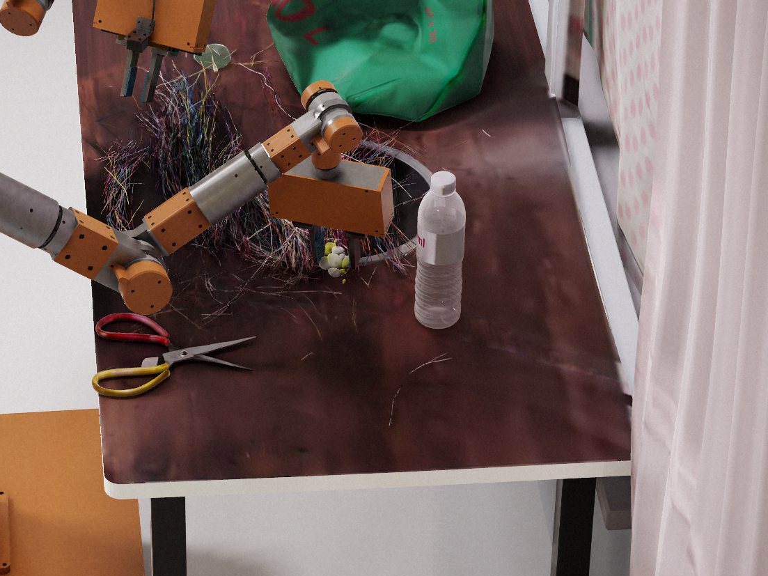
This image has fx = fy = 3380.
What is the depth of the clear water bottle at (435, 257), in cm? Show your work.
Physical size ≈ 6.2 cm
Edge pixels: (416, 256), (462, 259)
Apparent size = √((462 − 416)² + (259 − 256)²) = 46 px
Depth = focal length × physical size ÷ apparent size = 3380 × 6.2 ÷ 46 = 455.6 cm
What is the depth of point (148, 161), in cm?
484.5
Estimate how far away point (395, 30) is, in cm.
500.4
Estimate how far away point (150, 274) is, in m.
4.18
